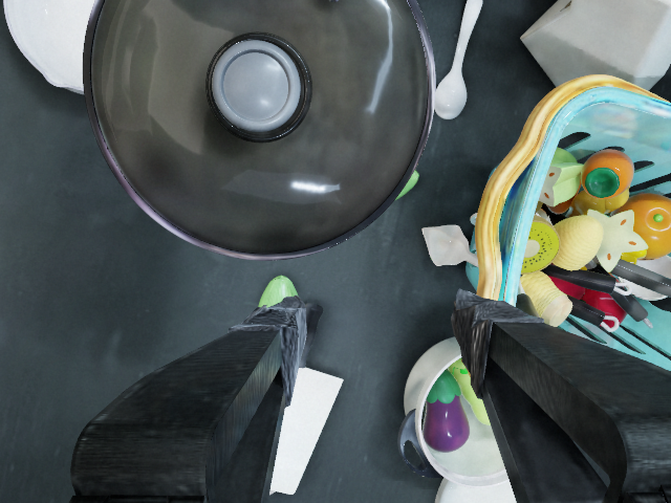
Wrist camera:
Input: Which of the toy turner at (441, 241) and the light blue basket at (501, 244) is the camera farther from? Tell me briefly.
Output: The toy turner is the more distant one.
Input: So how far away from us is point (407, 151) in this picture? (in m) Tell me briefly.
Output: Estimated at 0.180 meters.
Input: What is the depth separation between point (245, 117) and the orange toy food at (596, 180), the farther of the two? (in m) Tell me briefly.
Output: 0.211 meters more distance.
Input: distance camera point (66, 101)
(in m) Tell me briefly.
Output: It's 0.372 meters away.
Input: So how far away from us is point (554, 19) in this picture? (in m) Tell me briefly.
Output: That's 0.384 meters.
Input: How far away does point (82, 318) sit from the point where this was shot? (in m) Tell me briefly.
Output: It's roughly 0.387 meters from the lens.
